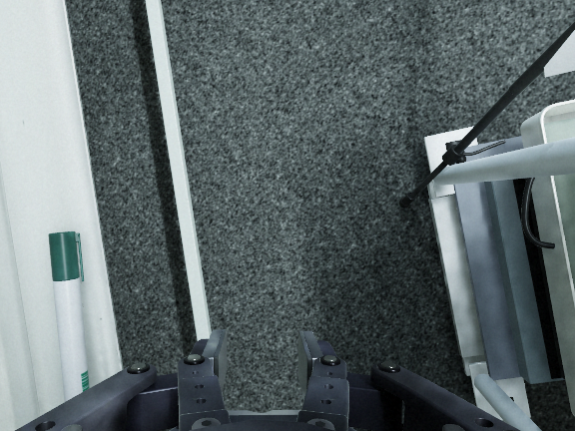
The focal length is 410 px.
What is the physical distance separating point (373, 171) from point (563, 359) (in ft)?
1.620

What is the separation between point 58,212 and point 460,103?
2.819 ft

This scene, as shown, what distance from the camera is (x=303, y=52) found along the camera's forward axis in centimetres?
93.3

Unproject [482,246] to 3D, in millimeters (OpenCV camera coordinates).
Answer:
(394, 64, 862)

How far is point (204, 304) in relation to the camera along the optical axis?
74.5 centimetres

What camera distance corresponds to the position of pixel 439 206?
900 mm

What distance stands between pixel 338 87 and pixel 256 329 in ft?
1.916

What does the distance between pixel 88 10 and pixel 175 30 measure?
223 millimetres

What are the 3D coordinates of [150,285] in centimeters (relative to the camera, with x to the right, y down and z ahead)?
(-32.9, 16.8, 97.0)

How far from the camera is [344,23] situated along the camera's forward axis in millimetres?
926

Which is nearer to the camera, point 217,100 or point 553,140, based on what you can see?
point 553,140

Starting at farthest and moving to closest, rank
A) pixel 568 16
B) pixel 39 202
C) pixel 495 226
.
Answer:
pixel 568 16, pixel 495 226, pixel 39 202

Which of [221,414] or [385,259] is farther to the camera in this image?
[385,259]

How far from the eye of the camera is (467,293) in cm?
90.4

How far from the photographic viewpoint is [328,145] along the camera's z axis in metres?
0.935

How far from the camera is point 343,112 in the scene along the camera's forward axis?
3.054 ft

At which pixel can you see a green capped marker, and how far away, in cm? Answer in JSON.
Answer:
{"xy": [75, 363], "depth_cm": 27.7}

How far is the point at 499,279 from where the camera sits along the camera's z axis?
862mm
